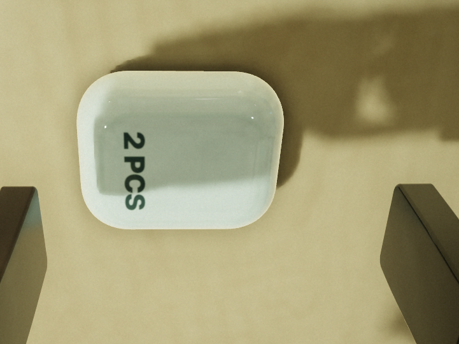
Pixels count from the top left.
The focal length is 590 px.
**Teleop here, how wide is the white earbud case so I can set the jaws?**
0.051 m

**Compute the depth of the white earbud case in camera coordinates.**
0.145 m

